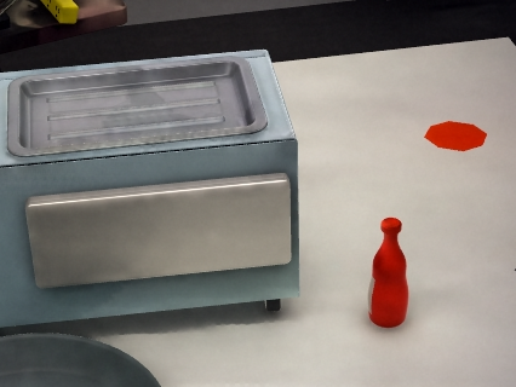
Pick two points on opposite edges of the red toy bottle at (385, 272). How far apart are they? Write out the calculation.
Actual span ~ 3.1 cm
Endpoints: (371, 272), (405, 272)
Apparent span = 405 - 371 = 34 px
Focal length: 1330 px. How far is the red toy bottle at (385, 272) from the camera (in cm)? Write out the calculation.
Distance from the camera = focal length * actual span / apparent span = 1330 * 3.1 / 34 = 121.3 cm
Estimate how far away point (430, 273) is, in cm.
132.3
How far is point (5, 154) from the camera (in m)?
1.150
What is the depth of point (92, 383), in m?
1.199
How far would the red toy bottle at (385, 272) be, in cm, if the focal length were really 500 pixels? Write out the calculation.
Distance from the camera = focal length * actual span / apparent span = 500 * 3.1 / 34 = 45.6 cm
